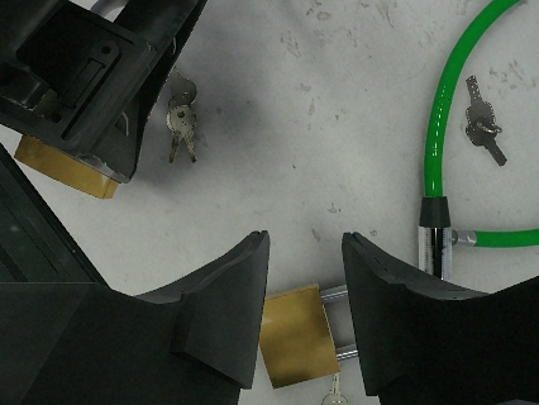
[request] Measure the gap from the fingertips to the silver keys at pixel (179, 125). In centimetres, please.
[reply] 14.1
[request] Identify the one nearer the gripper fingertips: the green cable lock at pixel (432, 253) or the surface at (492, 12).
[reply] green cable lock at pixel (432, 253)
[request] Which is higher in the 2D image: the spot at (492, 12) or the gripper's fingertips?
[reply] the spot at (492, 12)
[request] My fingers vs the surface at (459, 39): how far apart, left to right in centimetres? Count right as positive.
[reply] 11.5
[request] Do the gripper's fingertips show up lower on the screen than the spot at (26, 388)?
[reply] no
